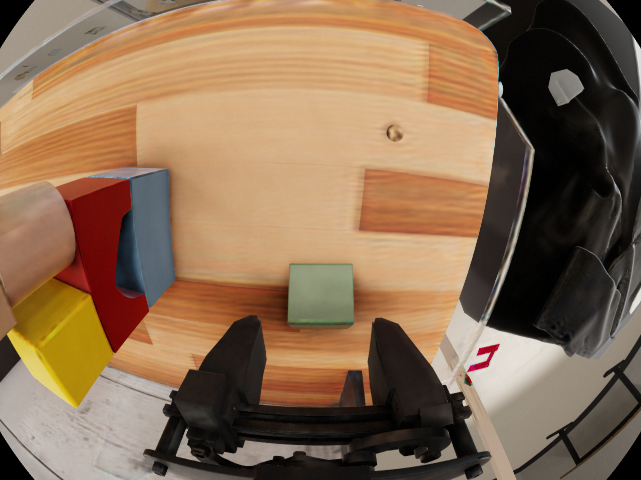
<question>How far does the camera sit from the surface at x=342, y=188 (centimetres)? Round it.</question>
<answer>11</answer>
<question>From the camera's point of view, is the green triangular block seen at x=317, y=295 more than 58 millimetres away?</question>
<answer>yes</answer>
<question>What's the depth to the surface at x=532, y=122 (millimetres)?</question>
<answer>176</answer>
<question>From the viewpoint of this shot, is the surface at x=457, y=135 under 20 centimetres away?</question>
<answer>yes</answer>
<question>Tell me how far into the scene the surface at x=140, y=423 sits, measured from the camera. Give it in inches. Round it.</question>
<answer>5</answer>
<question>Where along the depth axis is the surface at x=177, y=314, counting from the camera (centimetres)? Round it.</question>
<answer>13</answer>
